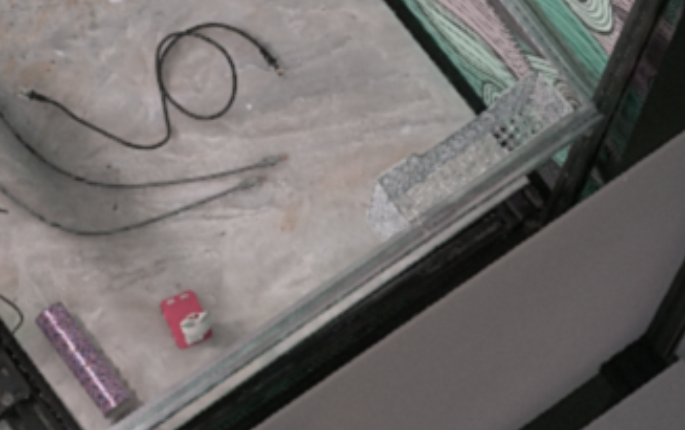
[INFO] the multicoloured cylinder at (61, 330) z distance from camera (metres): 4.33
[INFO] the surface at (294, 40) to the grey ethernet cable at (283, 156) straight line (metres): 0.18
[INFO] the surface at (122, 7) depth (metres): 4.54
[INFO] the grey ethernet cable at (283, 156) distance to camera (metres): 4.47
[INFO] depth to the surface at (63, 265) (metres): 4.40
